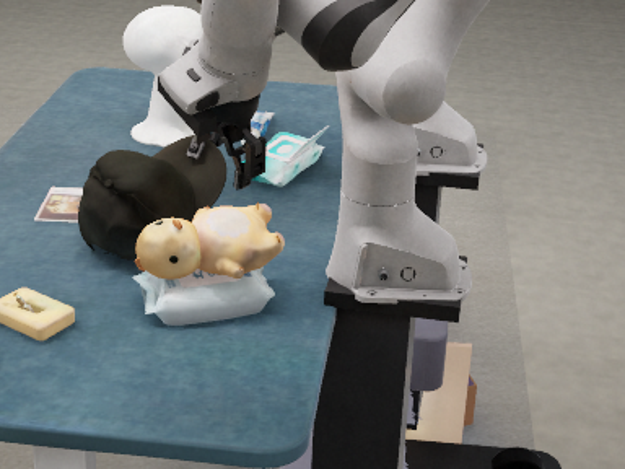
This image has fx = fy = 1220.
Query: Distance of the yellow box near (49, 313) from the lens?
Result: 1.73 m
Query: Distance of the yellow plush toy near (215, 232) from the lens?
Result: 1.75 m
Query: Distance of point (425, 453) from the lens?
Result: 2.69 m
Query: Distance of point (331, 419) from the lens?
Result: 1.94 m
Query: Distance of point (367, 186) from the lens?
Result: 1.77 m
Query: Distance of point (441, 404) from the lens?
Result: 2.74 m
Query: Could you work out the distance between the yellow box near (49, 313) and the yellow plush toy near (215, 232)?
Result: 0.26 m
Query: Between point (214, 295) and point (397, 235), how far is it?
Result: 0.29 m
